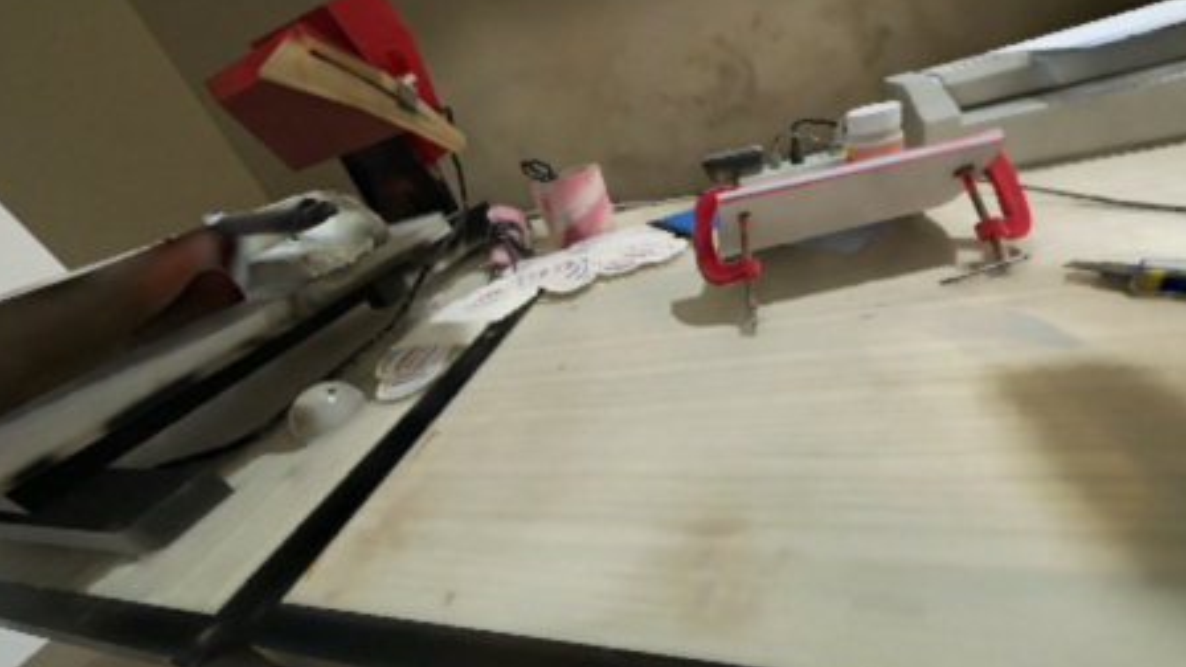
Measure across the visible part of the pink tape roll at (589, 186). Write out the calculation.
True size ≈ 11.3 cm
Edge pixels: (537, 204), (603, 177)
Size in the image = √((603 - 537)² + (204 - 177)²) = 71 px
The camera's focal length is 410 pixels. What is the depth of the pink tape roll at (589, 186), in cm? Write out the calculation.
Depth = focal length × true size / size in the image = 410 × 11.3 / 71 = 65.3 cm
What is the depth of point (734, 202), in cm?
33.6
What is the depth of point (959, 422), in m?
0.216
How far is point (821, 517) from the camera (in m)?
0.193
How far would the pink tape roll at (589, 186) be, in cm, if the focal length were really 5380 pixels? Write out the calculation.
Depth = focal length × true size / size in the image = 5380 × 11.3 / 71 = 856.3 cm
